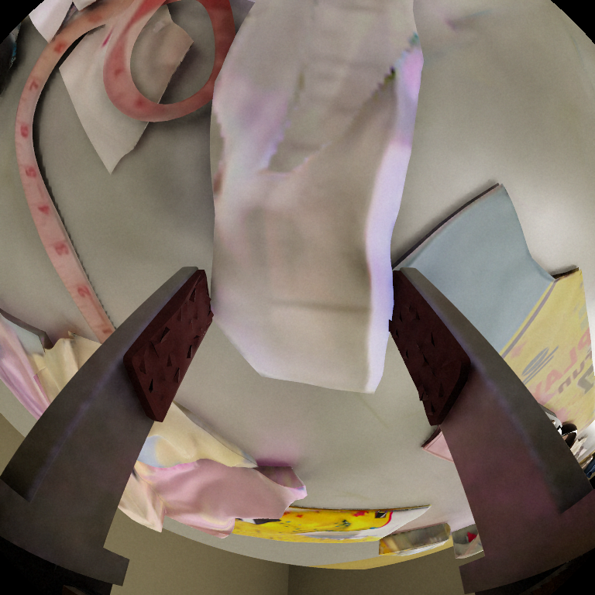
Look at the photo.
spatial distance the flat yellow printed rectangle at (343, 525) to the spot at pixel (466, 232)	12.8 inches.
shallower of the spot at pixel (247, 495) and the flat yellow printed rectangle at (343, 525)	The spot at pixel (247, 495).
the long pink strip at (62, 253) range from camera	3.9 inches.
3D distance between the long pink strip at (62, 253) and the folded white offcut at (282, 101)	5.1 inches.
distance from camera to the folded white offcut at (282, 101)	1.6 inches.
